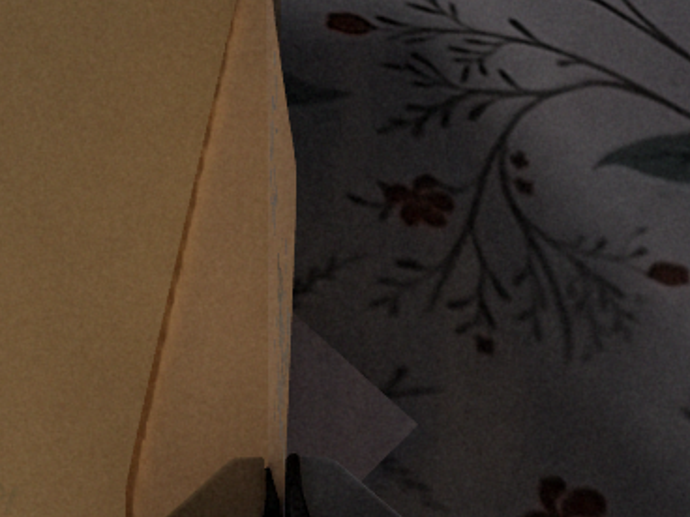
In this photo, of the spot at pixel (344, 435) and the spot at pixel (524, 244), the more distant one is the spot at pixel (524, 244).
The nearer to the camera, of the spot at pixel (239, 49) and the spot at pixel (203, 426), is the spot at pixel (203, 426).
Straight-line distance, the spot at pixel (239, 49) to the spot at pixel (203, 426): 6.6 cm.
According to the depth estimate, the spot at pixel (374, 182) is 24.8 cm from the camera.
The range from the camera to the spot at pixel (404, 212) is 24.6 cm.
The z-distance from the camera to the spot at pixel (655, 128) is 27.6 cm.
